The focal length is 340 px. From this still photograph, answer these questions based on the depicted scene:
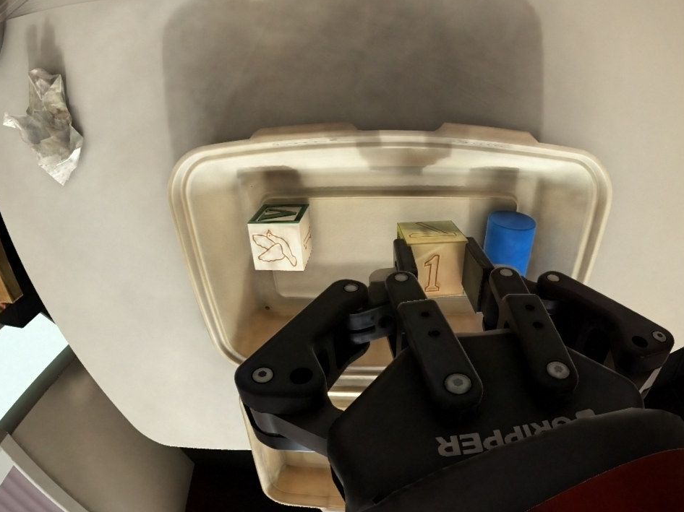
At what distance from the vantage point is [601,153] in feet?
0.573

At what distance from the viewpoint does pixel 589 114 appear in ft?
0.542

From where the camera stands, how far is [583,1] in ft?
0.434

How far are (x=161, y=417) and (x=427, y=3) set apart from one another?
1.575ft

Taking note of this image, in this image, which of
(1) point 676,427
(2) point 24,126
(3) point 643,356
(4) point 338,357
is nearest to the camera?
(1) point 676,427

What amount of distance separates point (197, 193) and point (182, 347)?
175 mm

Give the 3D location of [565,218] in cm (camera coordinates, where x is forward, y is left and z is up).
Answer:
(17.0, -13.1, 2.2)

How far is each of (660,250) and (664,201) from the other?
45 mm

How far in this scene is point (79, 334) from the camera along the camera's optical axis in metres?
0.309

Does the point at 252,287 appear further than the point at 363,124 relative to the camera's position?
Yes

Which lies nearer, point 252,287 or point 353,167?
point 353,167

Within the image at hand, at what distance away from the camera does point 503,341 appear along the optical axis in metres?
0.088

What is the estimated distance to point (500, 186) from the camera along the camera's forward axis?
190 millimetres

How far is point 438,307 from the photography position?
0.096 m

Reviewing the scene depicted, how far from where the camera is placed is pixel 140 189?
0.223 meters

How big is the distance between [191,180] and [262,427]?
0.445 ft

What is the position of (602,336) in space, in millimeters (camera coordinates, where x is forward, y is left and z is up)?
(99, -96, -31)
